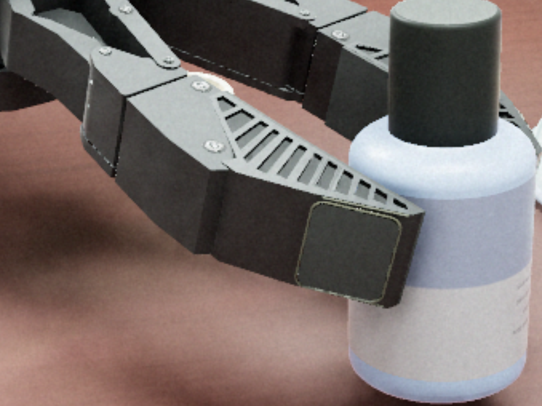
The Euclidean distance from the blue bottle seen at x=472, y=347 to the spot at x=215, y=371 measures 3.5 in.
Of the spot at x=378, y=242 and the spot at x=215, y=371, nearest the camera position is the spot at x=378, y=242.
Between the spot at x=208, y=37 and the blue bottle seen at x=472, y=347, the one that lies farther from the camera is the spot at x=208, y=37.
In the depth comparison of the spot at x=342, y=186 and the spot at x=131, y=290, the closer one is the spot at x=342, y=186.
